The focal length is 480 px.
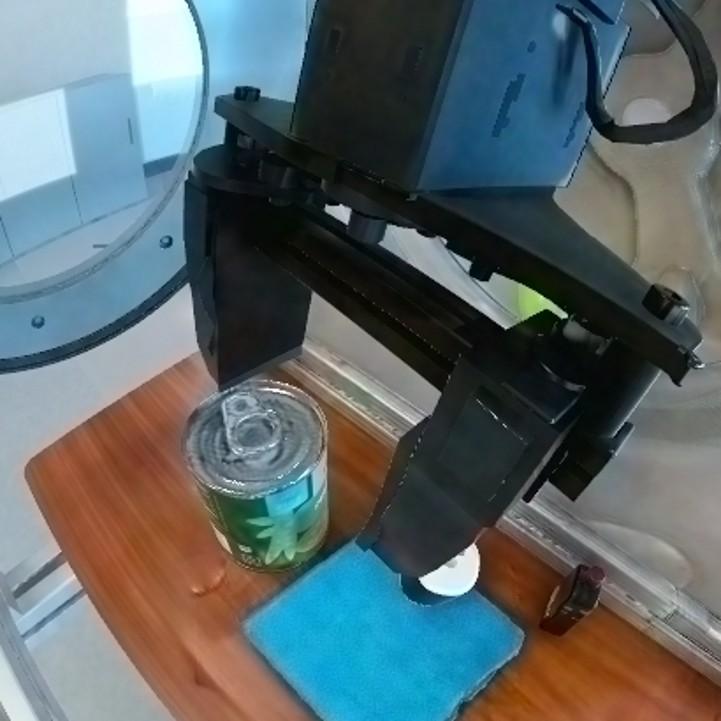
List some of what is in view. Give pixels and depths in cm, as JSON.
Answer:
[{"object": "blue folded cloth", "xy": [349, 658], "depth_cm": 19.7}, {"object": "small black bottle", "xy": [556, 612], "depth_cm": 20.0}]

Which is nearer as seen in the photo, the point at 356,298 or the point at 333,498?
the point at 356,298

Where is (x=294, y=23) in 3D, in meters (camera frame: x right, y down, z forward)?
(-0.032, -0.157, 0.185)

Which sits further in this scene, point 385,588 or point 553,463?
point 385,588

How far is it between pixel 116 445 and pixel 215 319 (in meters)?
0.245

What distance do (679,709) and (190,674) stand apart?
265mm

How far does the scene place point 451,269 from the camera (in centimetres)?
25.3

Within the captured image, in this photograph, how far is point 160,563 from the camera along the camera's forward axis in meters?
0.235

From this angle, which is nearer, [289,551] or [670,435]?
[670,435]

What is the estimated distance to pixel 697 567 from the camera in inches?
6.89

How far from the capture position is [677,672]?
0.187 m

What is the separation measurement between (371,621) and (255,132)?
0.714ft

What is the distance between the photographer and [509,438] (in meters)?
0.053

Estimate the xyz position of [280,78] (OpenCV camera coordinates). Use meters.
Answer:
(-0.039, -0.135, 0.200)

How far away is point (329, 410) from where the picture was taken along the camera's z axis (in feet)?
1.079

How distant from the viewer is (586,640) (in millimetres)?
208

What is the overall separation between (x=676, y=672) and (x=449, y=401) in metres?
0.268

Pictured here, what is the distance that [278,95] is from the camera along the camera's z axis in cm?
20.5
